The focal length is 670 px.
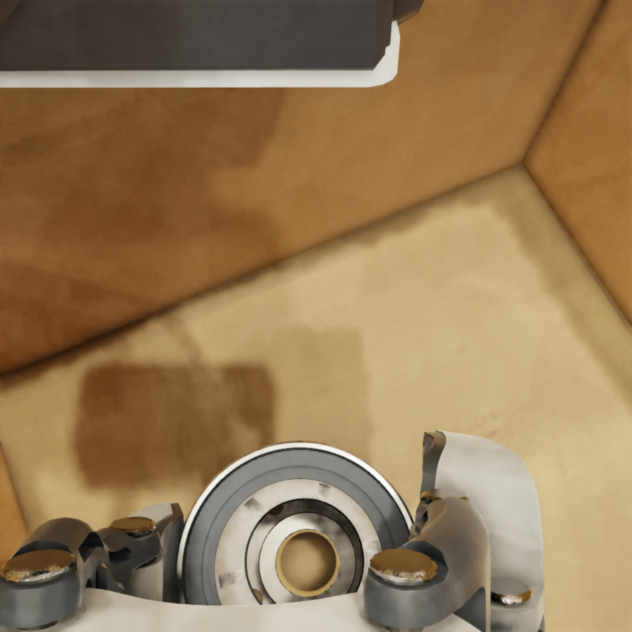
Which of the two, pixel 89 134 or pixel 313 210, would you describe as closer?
pixel 89 134

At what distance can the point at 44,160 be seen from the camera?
5.98 inches

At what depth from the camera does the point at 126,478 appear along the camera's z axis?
0.228m

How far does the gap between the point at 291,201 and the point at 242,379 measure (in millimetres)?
67

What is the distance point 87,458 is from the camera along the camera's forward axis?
23.0 cm

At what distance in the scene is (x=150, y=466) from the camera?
0.229m

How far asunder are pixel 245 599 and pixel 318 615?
0.354 feet

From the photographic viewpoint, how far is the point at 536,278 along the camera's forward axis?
0.252 meters

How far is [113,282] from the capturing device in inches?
8.45

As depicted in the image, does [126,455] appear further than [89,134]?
Yes

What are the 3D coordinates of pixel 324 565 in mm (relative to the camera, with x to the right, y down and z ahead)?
(3, 82, 219)

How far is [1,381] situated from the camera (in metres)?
0.239

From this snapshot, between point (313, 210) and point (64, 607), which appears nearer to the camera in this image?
point (64, 607)

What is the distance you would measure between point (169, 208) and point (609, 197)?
146mm

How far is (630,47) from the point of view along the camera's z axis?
18.9cm

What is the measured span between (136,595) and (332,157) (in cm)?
13.7

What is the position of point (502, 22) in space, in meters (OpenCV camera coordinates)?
(0.050, -0.078, 0.179)
